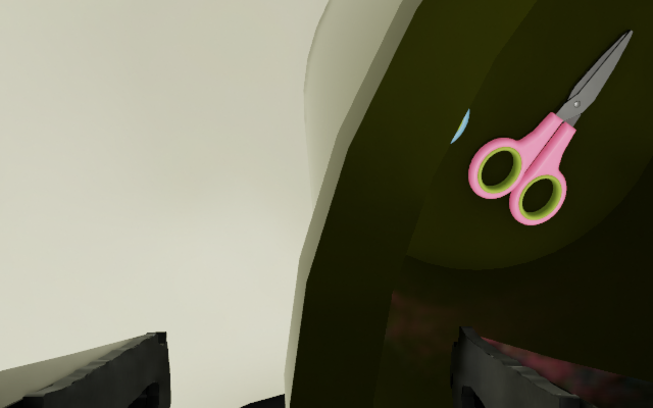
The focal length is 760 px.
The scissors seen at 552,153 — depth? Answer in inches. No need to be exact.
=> 17 inches
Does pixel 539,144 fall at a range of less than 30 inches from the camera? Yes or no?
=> Yes
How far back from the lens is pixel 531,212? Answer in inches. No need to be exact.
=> 18 inches
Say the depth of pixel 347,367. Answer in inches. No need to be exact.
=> 5 inches
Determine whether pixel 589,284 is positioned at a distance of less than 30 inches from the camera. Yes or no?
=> Yes
